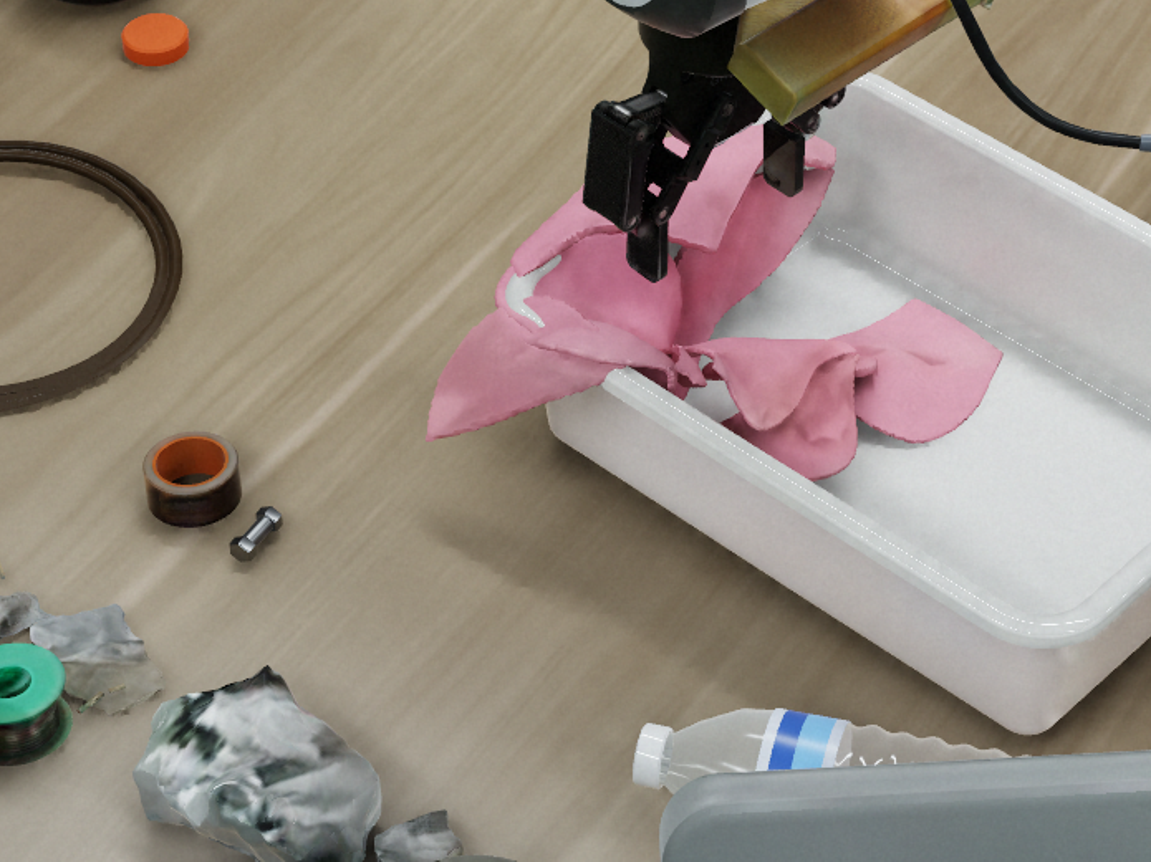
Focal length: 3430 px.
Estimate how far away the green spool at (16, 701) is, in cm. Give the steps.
Actual span ≈ 5.5 cm
Edge pixels: (16, 643), (16, 765)
Span in the image = 765 - 643 = 122 px
Depth = focal length × actual span / span in the image = 3430 × 5.5 / 122 = 154.6 cm
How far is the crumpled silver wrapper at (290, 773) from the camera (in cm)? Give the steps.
Actual span ≈ 10.8 cm
Edge pixels: (152, 720), (380, 809)
Span in the image = √((380 - 152)² + (809 - 720)²) = 245 px
Depth = focal length × actual span / span in the image = 3430 × 10.8 / 245 = 151.2 cm
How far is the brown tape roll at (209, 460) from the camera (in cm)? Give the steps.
Actual span ≈ 4.5 cm
Edge pixels: (145, 485), (240, 473)
Span in the image = √((240 - 145)² + (485 - 473)²) = 96 px
Depth = focal length × actual span / span in the image = 3430 × 4.5 / 96 = 160.8 cm
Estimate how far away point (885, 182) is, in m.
1.821
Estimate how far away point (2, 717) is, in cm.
152.7
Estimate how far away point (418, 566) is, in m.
1.654
